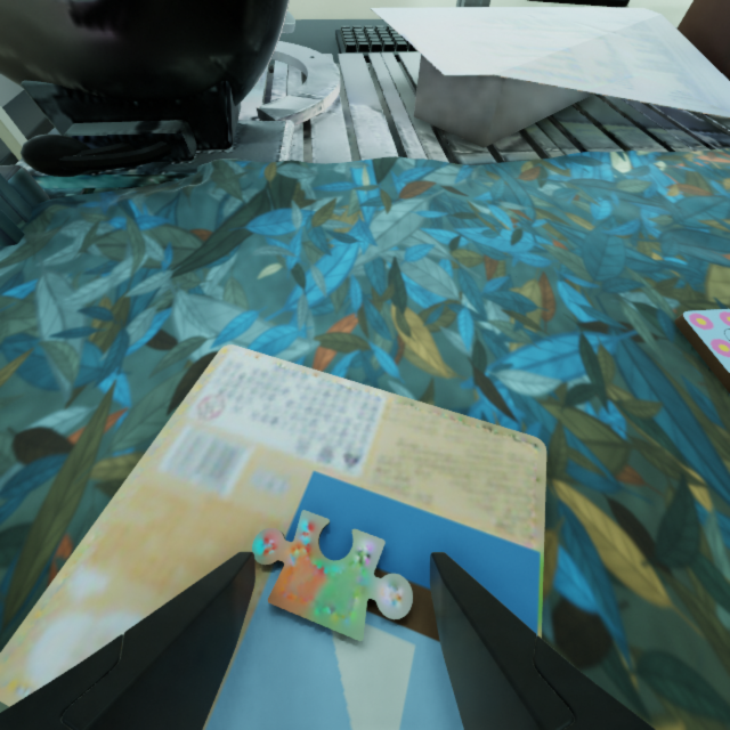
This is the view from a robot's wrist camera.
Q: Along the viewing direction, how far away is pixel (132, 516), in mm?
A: 109mm
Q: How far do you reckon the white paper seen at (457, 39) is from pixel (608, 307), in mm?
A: 269mm
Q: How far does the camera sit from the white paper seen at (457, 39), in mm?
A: 270mm
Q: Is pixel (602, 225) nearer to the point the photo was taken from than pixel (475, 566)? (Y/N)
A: N
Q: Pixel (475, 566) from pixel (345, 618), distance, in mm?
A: 44mm
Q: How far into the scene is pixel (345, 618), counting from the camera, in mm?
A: 93mm
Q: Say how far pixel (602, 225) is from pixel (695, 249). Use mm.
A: 54mm
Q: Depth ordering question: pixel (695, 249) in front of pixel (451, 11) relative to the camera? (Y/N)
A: Y
